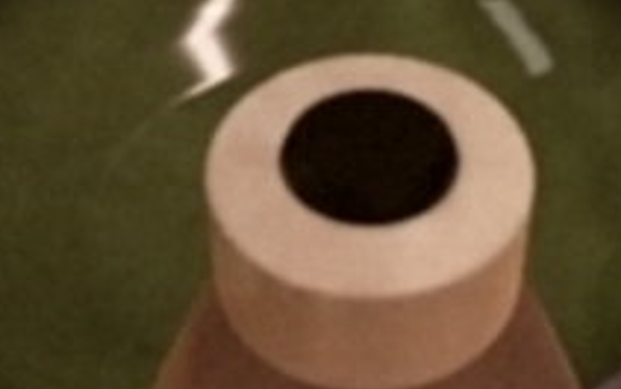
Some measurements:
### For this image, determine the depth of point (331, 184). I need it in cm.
13.4

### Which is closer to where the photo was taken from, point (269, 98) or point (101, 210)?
point (269, 98)

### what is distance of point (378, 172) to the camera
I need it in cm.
13.5

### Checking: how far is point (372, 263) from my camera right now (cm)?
13.2

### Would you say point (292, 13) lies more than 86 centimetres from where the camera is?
No

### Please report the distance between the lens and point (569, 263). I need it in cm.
33.4

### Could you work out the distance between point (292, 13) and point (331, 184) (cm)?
26.5

